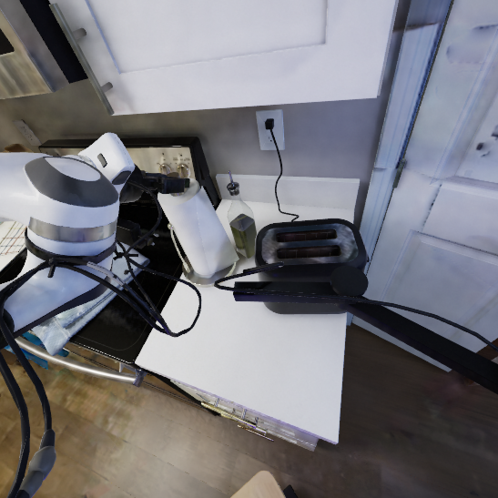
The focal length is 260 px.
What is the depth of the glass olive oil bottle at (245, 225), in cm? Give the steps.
Physical size ≈ 6.9 cm
Opposite edges: (231, 229), (254, 223)
Size in pixels = √((254 − 231)² + (229 − 223)²) = 24 px
Distance = focal length × physical size / size in pixels = 260 × 6.9 / 24 = 74.8 cm
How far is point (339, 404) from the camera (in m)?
0.51
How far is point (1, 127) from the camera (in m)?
1.21
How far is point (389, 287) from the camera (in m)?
1.09
